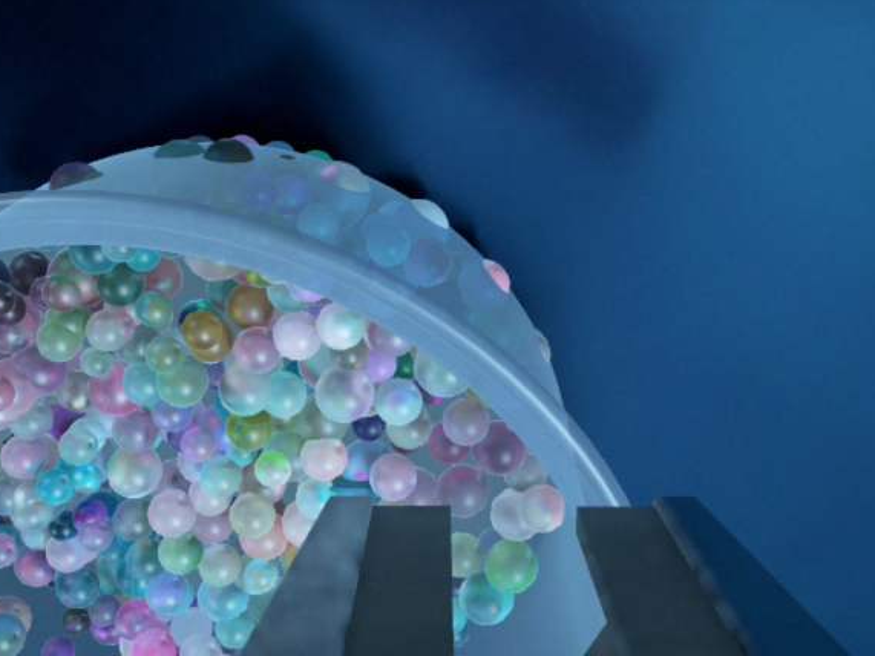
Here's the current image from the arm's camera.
> how far the pearly bead @ x=144, y=469 from gripper fingers
Give it in metres. Format: JSON
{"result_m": 0.112}
> From the tips of the fingers, how far forward along the approach axis is the green bead @ x=186, y=558 (metres)? Format: JSON
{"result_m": 0.097}
> What advance is still needed to bring the fingertips level with the pink bead @ x=25, y=391 (metres)? Format: JSON
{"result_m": 0.083}
